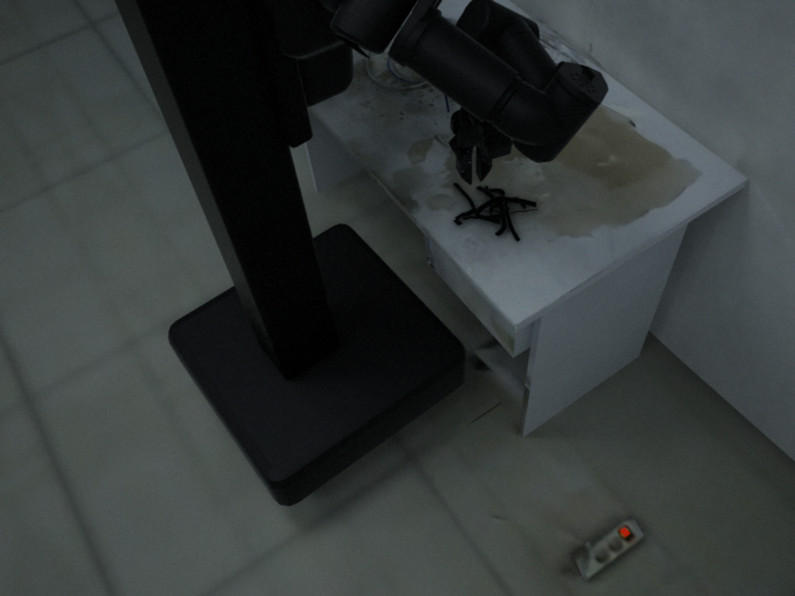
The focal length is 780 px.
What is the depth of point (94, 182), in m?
2.735
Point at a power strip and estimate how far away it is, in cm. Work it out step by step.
Position in the image: (595, 549)
Edges: (576, 567), (637, 524)
Apparent size = √((637 − 576)² + (567 − 524)²) = 75 px
True size ≈ 18.5 cm
Distance = focal length × true size / apparent size = 780 × 18.5 / 75 = 192.4 cm
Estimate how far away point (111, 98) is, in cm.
298.7
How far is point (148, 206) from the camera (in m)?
2.653
